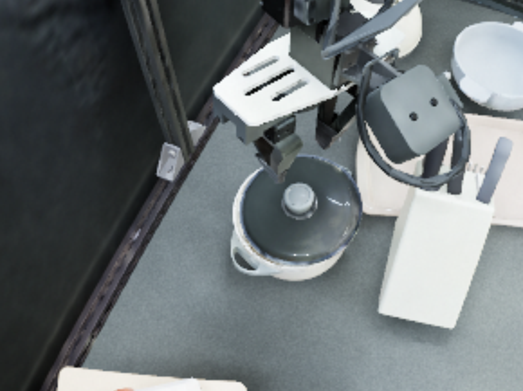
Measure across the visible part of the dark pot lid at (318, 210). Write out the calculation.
True size ≈ 11.3 cm
Opposite edges: (239, 210), (362, 210)
Size in pixels = 362 - 239 = 123 px
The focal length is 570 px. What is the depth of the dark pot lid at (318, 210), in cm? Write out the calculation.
Depth = focal length · true size / size in pixels = 570 · 11.3 / 123 = 52.4 cm
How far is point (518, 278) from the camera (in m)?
0.556
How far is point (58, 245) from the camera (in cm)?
44.7
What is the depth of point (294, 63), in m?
0.381
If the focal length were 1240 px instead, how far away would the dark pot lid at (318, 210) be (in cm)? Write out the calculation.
Depth = focal length · true size / size in pixels = 1240 · 11.3 / 123 = 113.9 cm
